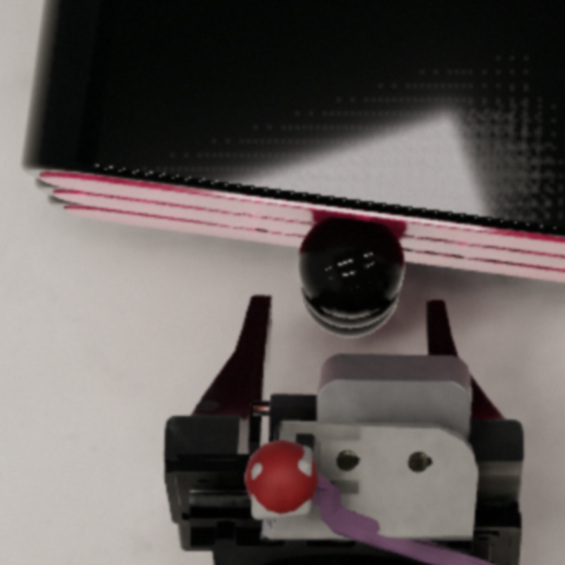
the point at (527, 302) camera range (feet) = 5
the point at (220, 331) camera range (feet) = 5
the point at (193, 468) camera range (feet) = 4
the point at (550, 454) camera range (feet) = 5
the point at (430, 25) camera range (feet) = 4
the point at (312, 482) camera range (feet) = 4
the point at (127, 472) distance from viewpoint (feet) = 5
